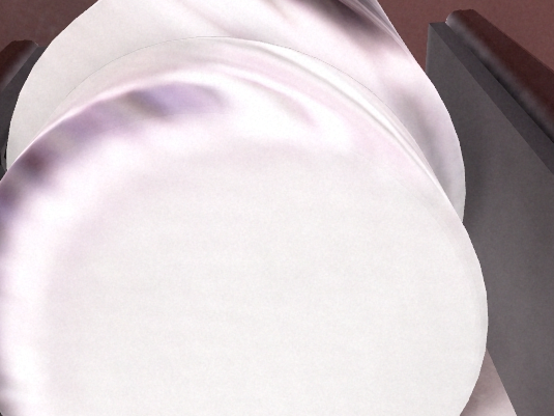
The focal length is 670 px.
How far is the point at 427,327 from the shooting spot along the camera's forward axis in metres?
0.05

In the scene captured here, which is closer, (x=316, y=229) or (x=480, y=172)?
(x=316, y=229)

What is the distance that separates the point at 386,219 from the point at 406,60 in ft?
0.07

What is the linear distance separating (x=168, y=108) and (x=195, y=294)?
0.044ft

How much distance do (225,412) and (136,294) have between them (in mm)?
13

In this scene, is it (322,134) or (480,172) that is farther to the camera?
(480,172)

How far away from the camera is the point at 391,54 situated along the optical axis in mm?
61

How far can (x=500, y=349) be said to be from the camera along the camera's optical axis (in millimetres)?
65

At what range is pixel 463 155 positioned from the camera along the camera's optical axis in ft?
0.24

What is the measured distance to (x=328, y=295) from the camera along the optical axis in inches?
1.86

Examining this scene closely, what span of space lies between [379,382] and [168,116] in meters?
0.03

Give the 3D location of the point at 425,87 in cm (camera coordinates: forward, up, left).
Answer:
(6.3, 1.1, -1.4)

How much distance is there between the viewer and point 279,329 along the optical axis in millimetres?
48

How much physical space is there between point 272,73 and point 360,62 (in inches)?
0.59

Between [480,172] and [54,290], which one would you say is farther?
[480,172]

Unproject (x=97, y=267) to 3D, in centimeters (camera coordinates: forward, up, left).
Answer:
(4.5, -0.4, 1.2)

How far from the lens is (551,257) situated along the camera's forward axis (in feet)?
0.17

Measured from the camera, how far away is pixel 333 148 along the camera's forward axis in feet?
0.14

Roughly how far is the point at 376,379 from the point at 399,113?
2.3 centimetres

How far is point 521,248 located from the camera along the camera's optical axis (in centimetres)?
5.8

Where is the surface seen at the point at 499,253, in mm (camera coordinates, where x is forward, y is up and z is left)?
(64, -4, -21)
